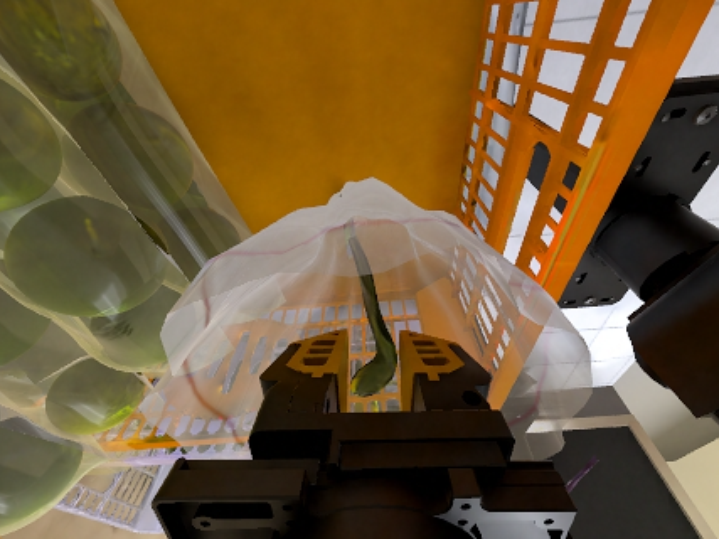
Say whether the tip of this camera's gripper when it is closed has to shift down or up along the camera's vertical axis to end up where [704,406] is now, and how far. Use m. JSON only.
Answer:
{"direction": "down", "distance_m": 0.030}

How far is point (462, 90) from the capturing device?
0.589 feet

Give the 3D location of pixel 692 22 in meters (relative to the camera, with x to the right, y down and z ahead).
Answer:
(0.074, -0.054, 0.063)

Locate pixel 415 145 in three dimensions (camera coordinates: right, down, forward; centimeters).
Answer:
(3.8, -8.4, 20.2)

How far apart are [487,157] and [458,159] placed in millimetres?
44

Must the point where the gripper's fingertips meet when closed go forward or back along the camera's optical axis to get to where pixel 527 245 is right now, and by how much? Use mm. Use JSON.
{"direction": "back", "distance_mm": 42}

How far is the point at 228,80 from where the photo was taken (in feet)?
0.58

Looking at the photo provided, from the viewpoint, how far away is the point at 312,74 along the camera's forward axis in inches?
6.91

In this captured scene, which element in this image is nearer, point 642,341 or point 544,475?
point 544,475

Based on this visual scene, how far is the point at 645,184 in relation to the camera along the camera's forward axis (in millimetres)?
214

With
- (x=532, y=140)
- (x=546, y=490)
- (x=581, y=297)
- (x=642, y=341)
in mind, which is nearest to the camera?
(x=546, y=490)

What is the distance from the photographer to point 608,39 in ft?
0.27

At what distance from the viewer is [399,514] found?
0.216 ft

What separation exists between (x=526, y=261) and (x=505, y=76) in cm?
8.8

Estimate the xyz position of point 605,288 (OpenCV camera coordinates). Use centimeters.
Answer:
(24.6, 1.9, 28.8)

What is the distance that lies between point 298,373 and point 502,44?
0.576 ft

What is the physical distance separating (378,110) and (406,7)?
51 mm

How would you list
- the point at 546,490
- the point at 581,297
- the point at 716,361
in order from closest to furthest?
the point at 546,490 < the point at 716,361 < the point at 581,297

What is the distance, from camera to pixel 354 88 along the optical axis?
0.590 feet

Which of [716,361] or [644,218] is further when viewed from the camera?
[644,218]

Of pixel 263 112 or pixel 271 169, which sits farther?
pixel 271 169

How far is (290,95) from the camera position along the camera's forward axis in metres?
0.18

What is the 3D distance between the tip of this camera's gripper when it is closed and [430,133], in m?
0.14

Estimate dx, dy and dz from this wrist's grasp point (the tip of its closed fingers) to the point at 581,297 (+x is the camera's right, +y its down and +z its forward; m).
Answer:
(0.219, -0.012, 0.127)

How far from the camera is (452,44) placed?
165mm

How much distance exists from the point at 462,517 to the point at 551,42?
15.0 cm

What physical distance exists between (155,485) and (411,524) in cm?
57.3
